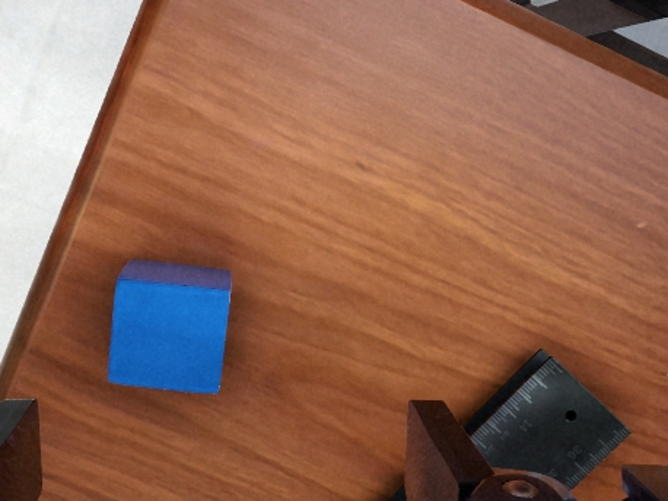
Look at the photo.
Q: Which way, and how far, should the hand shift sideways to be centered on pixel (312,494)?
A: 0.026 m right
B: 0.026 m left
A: A: 0.026 m right
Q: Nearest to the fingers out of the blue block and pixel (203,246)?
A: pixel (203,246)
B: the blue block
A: B: the blue block
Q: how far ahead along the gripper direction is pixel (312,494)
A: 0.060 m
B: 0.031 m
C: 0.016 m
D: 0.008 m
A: A: 0.060 m
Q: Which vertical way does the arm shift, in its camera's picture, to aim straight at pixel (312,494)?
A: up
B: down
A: B: down
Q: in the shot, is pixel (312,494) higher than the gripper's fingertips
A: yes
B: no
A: B: no
